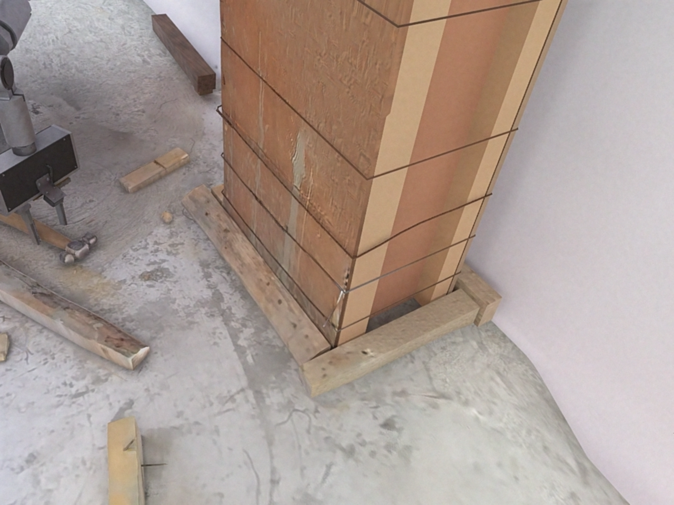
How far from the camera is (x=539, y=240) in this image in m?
0.978

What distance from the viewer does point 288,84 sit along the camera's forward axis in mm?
799

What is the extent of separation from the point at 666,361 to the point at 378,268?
43.7 cm

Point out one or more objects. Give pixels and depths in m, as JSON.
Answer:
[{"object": "wooden handled hammer", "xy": [65, 244], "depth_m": 1.065}, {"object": "stained wooden batten", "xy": [84, 329], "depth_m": 0.922}, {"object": "yellow batten", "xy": [132, 488], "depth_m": 0.735}, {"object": "short pale wood offcut", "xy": [152, 168], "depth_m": 1.252}]

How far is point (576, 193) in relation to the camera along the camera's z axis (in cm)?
88.7

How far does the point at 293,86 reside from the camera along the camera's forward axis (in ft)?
2.598

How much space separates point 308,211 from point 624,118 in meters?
0.450

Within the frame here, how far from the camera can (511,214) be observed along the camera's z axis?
1.013m

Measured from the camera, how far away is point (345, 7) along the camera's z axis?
641 mm

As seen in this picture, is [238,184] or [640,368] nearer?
[640,368]

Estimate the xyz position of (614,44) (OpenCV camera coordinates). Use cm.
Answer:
(36.1, -27.1, 76.2)

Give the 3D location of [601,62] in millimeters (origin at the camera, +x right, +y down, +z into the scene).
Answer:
(354, -255, 785)

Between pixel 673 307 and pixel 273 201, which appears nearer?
pixel 673 307

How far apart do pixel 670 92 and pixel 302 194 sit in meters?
0.499

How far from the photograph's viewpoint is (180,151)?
4.254ft

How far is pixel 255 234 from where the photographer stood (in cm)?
107.2

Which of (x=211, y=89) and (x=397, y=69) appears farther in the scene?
(x=211, y=89)

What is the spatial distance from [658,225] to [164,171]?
940 millimetres
